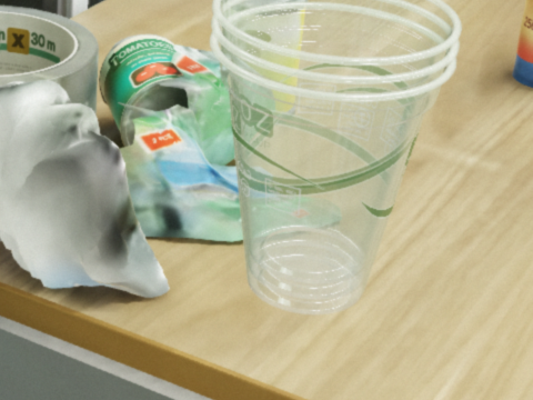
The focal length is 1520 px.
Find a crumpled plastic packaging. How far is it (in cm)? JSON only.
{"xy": [37, 173], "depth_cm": 59.1}
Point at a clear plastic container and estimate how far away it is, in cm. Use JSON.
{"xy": [359, 22], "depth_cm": 62.3}
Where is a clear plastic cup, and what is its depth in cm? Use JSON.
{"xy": [253, 63], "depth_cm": 55.7}
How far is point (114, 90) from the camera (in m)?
0.73
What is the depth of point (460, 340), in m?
0.61
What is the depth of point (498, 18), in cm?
92.8
